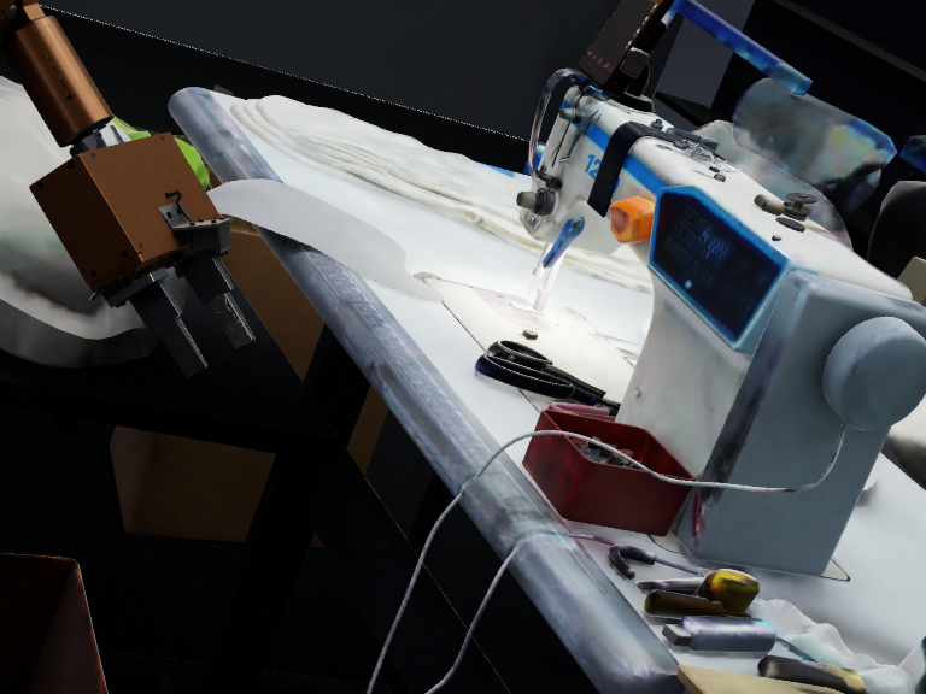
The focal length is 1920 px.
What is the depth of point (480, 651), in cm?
190.9
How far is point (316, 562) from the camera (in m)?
2.92
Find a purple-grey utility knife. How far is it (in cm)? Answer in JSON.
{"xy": [730, 641], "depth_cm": 123.6}
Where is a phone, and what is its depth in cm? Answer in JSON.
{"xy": [605, 72], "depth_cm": 167.6}
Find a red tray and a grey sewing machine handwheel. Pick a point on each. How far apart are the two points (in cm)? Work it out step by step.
Red tray: at (588, 490), depth ≈ 135.2 cm
Grey sewing machine handwheel: at (875, 368), depth ≈ 131.1 cm
Difference in the image plane ≈ 21.2 cm
Depth difference = 135.2 - 131.1 = 4.1 cm
Distance = sqrt(difference in the image plane^2 + depth difference^2) = sqrt(21.2^2 + 4.1^2) = 21.6 cm
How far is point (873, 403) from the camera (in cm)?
132.3
